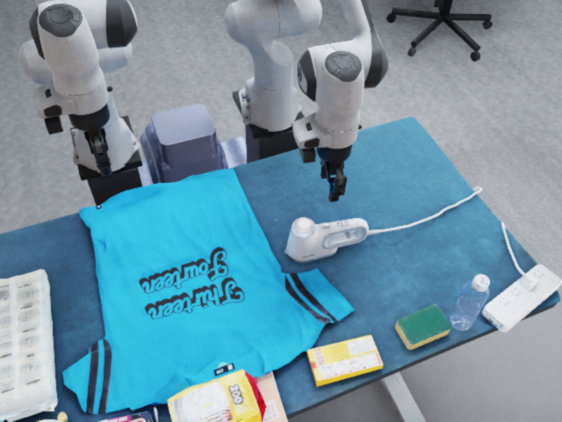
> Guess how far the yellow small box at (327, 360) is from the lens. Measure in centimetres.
Approximately 120 centimeters.
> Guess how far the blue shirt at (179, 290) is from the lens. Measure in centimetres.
Approximately 133 centimeters.
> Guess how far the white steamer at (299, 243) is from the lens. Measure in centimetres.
Approximately 134 centimeters.
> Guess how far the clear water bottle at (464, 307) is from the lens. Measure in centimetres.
Approximately 120 centimeters.
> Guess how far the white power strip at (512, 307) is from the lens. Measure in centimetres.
Approximately 128 centimeters.
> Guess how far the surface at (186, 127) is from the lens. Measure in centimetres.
Approximately 167 centimeters.
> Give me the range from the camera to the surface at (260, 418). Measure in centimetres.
Approximately 109 centimeters.
